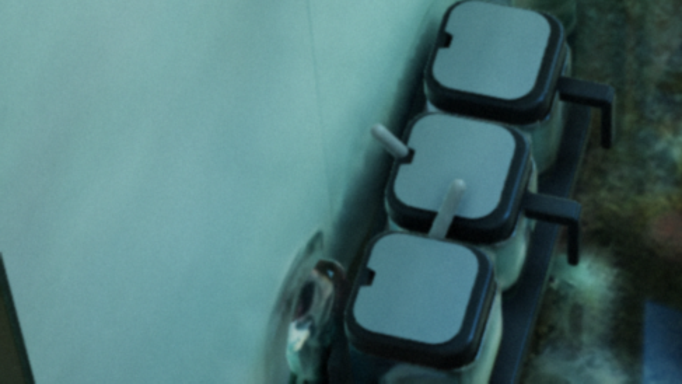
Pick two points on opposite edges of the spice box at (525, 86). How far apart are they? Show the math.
Physical size ≈ 12.8 cm
Opposite edges: (438, 28), (611, 144)
Apparent size = √((611 − 438)² + (144 − 28)²) = 208 px
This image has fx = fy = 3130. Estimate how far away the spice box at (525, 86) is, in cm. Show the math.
Distance = focal length × physical size ÷ apparent size = 3130 × 12.8 ÷ 208 = 192.6 cm
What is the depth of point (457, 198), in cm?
179.2
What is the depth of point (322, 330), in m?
1.79
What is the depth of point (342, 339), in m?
1.79
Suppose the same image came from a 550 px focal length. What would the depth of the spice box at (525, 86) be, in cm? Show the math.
Distance = focal length × physical size ÷ apparent size = 550 × 12.8 ÷ 208 = 33.8 cm
